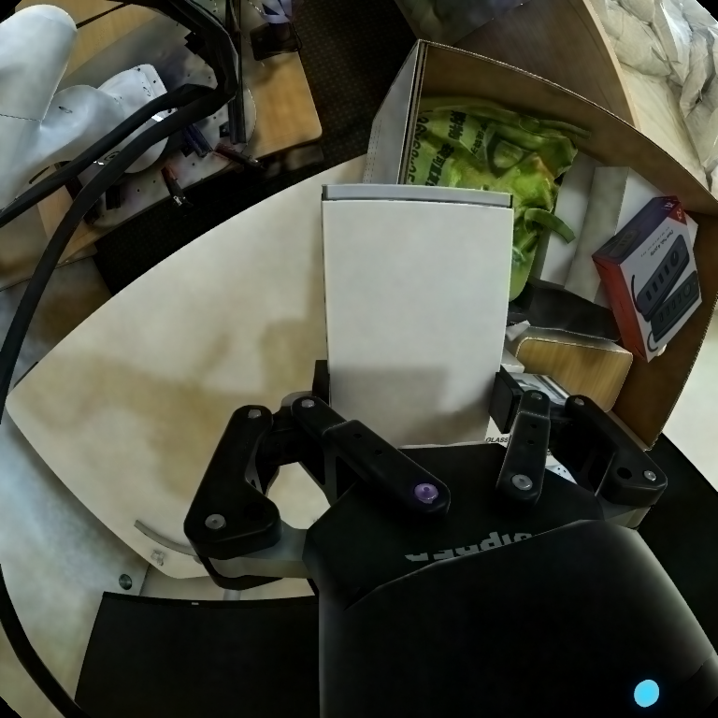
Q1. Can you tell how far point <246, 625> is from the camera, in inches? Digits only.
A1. 18.2

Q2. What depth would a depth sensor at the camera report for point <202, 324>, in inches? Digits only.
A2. 18.8

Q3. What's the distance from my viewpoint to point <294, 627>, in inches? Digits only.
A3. 17.8

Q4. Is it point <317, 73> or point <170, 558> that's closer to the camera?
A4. point <170, 558>

